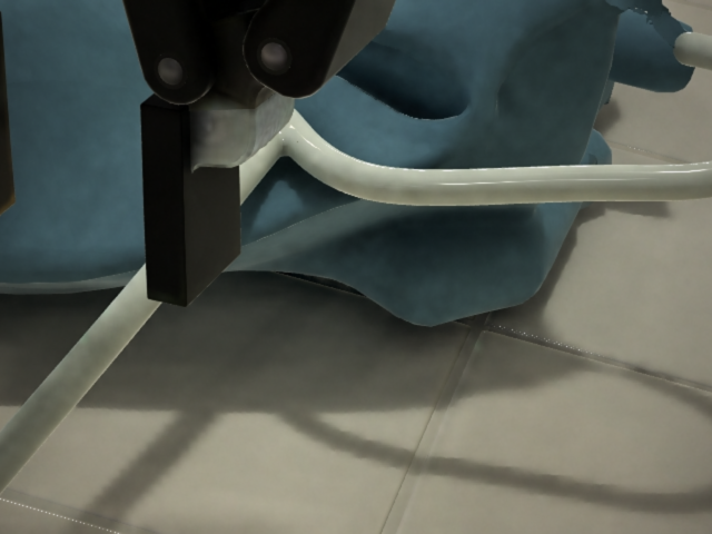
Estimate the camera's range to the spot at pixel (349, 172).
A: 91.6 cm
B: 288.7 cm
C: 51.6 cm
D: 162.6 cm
C
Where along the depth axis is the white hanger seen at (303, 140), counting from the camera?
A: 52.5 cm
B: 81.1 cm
A
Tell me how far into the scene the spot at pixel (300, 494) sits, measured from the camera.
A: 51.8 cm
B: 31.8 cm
A
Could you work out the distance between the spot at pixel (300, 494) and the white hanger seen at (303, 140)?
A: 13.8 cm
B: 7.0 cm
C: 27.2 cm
B
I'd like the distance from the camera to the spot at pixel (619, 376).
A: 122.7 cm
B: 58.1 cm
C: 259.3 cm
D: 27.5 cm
B
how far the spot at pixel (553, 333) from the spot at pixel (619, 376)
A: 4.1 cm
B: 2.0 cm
B
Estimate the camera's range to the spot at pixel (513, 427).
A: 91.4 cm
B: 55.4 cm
B
